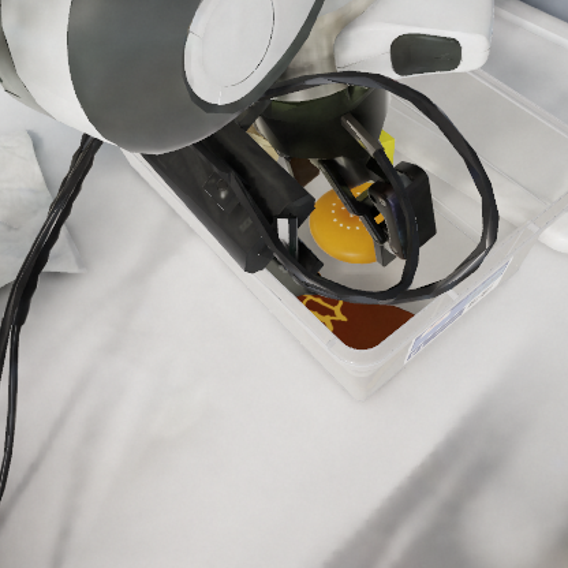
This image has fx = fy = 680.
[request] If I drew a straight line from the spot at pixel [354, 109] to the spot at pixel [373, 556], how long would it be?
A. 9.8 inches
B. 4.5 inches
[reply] A
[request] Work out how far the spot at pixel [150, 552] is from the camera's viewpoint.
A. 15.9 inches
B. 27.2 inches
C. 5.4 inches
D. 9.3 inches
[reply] A
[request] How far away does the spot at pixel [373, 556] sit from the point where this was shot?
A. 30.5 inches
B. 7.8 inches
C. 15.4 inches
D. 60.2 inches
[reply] C
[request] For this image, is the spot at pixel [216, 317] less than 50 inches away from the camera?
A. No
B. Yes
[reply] B
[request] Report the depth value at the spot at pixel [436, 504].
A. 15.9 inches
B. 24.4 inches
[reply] A
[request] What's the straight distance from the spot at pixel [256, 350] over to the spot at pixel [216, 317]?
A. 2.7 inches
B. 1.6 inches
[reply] B
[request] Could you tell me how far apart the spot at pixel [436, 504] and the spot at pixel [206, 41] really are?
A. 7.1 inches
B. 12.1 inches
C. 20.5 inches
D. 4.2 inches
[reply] B
